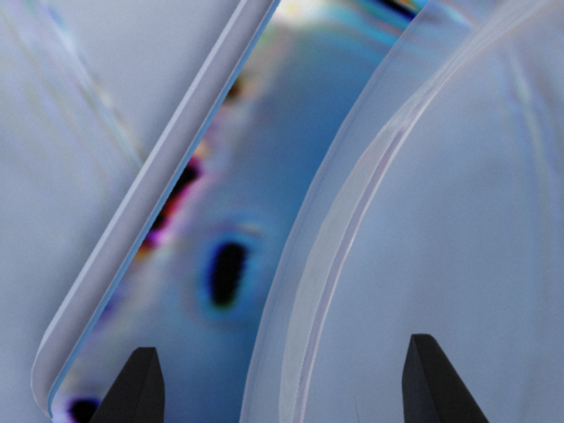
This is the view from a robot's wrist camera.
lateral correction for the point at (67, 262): Left
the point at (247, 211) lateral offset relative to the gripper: Left 0.008 m
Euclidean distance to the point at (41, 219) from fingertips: 0.091 m
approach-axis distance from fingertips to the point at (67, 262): 0.054 m
